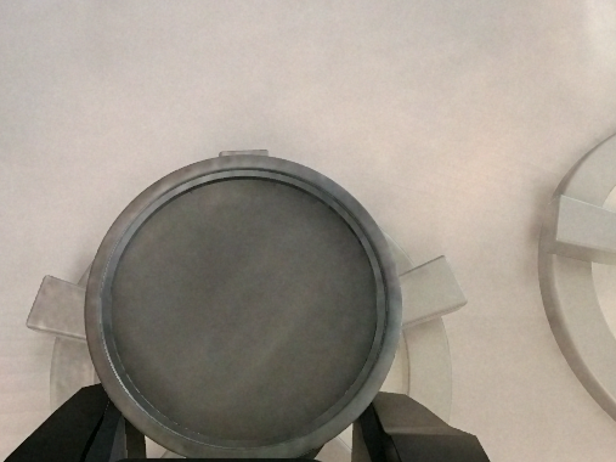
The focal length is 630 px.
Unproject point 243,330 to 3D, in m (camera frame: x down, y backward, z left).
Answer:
(0.021, -0.130, 0.013)

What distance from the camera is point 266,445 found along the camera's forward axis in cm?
12.0

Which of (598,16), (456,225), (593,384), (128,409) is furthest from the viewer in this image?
(598,16)

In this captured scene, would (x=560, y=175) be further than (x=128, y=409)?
Yes

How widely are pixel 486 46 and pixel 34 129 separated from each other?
18.2 cm

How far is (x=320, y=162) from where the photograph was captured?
9.38 inches

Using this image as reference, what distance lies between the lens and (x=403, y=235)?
0.757ft

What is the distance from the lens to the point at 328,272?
0.14 metres

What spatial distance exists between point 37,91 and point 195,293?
15.2 centimetres

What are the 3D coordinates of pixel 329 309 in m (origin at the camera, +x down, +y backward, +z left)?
(0.016, -0.132, -0.005)

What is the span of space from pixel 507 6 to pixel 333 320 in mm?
192

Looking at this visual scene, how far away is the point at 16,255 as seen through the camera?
0.22 meters

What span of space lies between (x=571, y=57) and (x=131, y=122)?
178mm

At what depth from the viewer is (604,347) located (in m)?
0.21

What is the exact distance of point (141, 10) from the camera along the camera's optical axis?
0.26 m

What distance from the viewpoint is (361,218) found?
13.6 centimetres

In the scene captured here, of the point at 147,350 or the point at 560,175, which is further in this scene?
the point at 560,175
